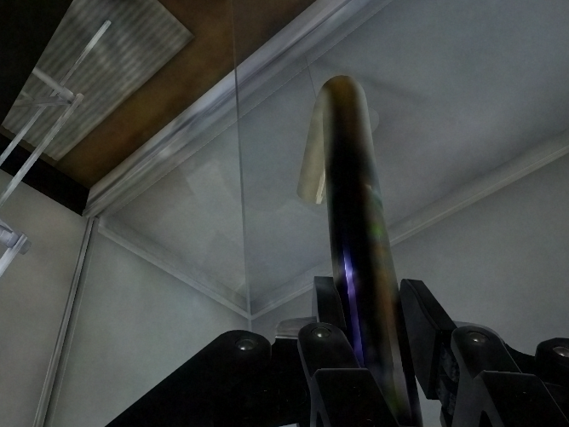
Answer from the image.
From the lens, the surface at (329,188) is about 19 centimeters away.
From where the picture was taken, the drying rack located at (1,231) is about 62 centimeters away.
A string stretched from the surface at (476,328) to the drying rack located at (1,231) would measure 64 centimeters.
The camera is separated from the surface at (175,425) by 9 centimeters.
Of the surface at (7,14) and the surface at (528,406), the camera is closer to the surface at (528,406).
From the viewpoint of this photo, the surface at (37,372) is 107 centimeters away.
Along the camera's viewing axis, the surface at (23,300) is 113 centimeters out.
